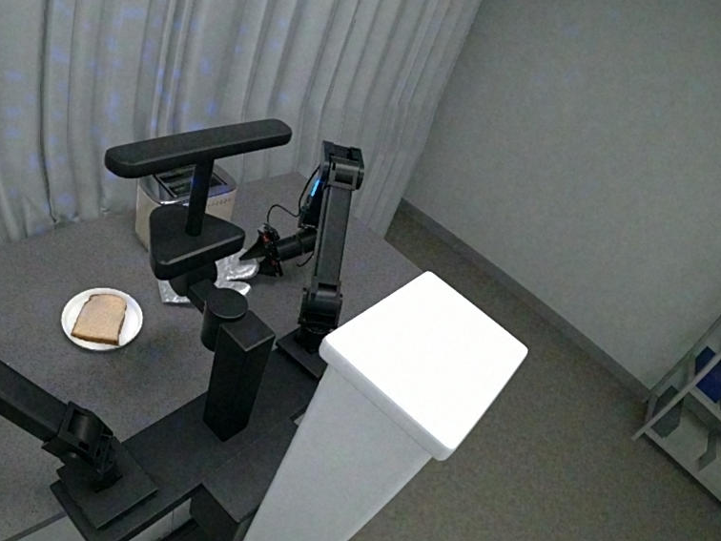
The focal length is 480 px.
When point (120, 131) and point (337, 195) are compared by camera distance, the farther is point (120, 131).
When point (278, 212) and point (3, 102) are compared by camera distance, the farther is point (278, 212).
When point (413, 315) and the bread slice at (98, 309) are compared by camera distance, the farther is the bread slice at (98, 309).
When the white plate at (135, 319) and point (331, 26) are compared by camera distance, the farther is point (331, 26).
The vector from the bread slice at (98, 309) to the white plate at (135, 319) has a length of nine centimetres.
